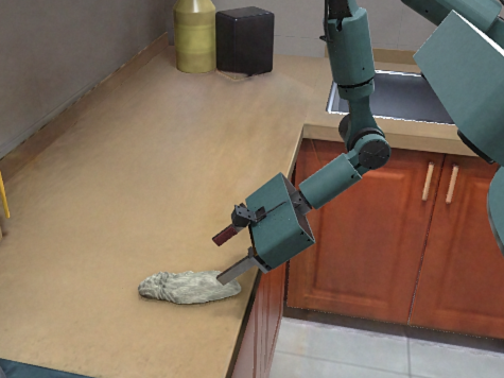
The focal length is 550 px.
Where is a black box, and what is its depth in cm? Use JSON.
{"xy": [232, 37], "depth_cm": 170.4}
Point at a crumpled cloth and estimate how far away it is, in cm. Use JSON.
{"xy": [150, 289], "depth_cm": 87.6}
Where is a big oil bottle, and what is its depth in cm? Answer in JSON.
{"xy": [187, 23], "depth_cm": 174.5}
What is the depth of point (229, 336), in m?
0.820
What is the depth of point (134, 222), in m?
1.073
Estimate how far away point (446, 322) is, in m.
1.741
